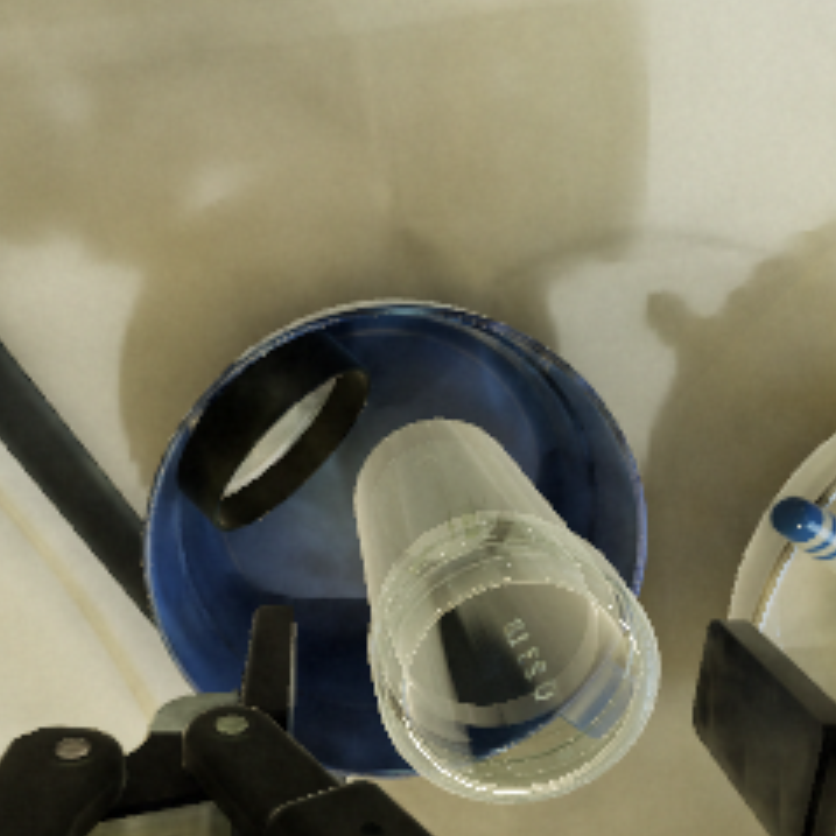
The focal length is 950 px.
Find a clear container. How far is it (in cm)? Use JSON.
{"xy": [494, 645], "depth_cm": 20.2}
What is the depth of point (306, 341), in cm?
20.1
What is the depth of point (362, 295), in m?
0.235
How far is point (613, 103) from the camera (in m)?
0.222
